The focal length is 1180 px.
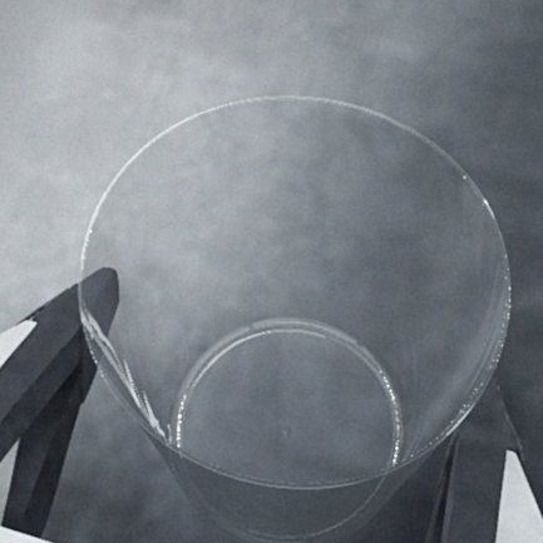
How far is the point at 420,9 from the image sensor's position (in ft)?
1.13

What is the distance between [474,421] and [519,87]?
0.403 ft

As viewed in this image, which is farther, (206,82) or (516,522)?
(206,82)

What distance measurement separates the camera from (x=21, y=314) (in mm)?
305

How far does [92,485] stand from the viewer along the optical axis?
28.6cm

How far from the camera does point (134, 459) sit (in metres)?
0.29

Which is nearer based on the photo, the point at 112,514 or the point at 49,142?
the point at 112,514

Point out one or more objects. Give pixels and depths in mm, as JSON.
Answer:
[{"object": "clear glass", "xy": [274, 295], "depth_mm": 287}]

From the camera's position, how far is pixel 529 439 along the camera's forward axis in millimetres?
291

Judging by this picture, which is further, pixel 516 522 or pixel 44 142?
pixel 44 142

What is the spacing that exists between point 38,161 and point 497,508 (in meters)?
0.17

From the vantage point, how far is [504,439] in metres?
0.24

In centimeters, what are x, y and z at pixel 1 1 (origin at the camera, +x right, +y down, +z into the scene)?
(-8.0, -8.0, 34.6)

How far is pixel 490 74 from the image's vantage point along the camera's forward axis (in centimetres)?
33.5

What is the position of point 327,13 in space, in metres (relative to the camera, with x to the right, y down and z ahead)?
(0.016, -0.075, 0.344)

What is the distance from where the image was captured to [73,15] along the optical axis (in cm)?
34.4

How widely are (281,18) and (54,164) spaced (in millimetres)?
79

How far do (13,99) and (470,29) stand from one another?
13.3 centimetres
